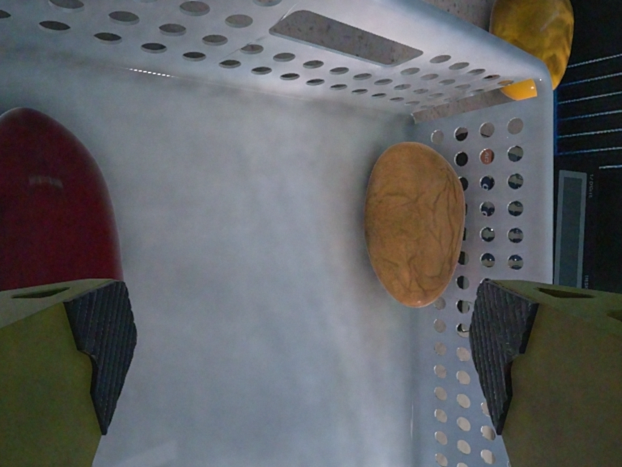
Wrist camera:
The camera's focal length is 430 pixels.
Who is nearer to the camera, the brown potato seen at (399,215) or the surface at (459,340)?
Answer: brown potato seen at (399,215)
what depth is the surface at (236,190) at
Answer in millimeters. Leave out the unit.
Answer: 195
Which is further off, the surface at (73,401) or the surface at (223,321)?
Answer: surface at (223,321)
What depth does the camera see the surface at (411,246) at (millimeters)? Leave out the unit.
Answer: 224
